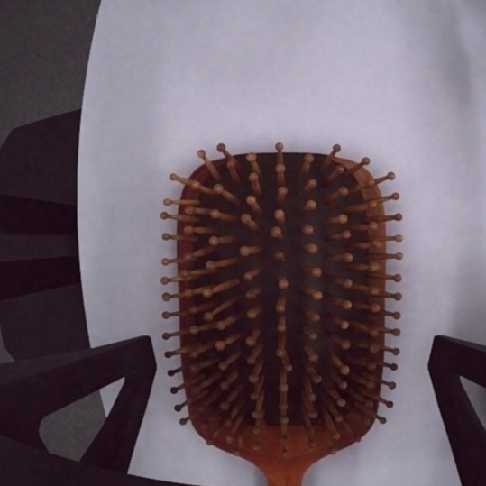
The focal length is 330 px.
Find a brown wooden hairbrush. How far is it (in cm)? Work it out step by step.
Location: (308, 238)
Edges: (173, 332), (399, 329)
Span in the image = √((399 − 173)² + (332 − 329)²) = 226 px
Physical span ≈ 8.2 cm
Distance from the camera = focal length × physical span / span in the image = 330 × 8.2 / 226 = 12.0 cm
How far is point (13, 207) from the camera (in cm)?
35.5
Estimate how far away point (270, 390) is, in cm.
11.9
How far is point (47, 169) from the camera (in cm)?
58.6
